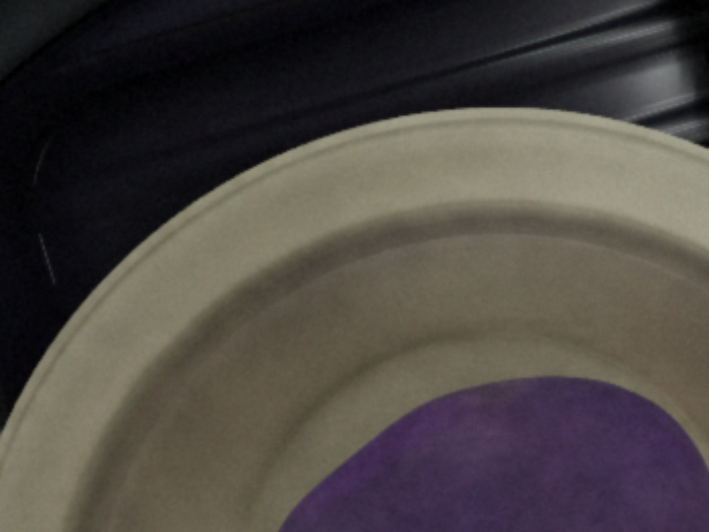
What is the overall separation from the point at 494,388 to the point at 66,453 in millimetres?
62

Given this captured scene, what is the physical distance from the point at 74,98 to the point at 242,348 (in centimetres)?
5.5

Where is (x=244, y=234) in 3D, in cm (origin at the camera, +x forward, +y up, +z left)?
(17.1, 0.4, 1.5)

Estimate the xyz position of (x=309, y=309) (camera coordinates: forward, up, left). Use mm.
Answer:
(187, -7, 7)

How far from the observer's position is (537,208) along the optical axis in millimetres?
168

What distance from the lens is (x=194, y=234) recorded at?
6.73 inches

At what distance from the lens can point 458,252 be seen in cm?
18.2

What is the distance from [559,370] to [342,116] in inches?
2.26

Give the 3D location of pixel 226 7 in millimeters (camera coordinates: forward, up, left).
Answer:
(186, 39, 19)

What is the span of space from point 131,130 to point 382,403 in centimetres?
6.4

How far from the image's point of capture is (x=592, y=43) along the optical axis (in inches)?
7.92

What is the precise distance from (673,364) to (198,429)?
7.9 cm

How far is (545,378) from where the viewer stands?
0.549ft

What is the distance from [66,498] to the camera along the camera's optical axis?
0.576 feet

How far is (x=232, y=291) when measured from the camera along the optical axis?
0.566 feet

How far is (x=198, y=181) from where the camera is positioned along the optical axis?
0.687 ft

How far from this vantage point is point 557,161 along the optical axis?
0.543ft
